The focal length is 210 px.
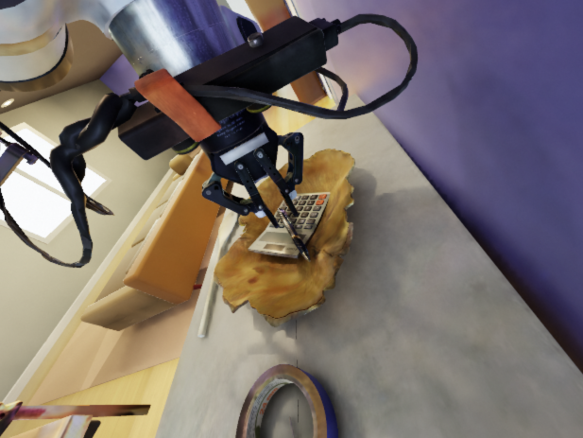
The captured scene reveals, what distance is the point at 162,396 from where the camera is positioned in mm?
1329

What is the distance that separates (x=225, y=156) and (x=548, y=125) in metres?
0.24

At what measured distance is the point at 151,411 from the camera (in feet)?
4.28

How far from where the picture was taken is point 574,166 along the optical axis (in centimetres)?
8.8

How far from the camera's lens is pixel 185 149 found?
0.16m

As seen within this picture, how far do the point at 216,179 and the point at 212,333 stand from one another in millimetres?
245

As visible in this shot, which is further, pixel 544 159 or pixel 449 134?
pixel 449 134

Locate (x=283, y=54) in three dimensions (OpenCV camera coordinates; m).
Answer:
(-0.003, -0.102, 0.139)

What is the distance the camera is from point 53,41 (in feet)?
0.56

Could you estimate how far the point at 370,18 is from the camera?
152 millimetres

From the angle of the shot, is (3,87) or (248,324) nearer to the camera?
(3,87)

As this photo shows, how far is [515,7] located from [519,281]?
211mm

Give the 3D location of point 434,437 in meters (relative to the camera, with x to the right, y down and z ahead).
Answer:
(0.107, 0.162, 0.139)

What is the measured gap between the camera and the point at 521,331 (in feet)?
0.47

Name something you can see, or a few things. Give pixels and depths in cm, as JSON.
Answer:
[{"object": "sofa", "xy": [168, 276], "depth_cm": 159.4}, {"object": "dark pen", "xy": [297, 241], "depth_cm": 28.8}]

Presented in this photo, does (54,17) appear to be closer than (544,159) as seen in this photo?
No

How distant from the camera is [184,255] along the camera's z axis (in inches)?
70.30

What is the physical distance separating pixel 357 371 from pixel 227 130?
0.853 feet
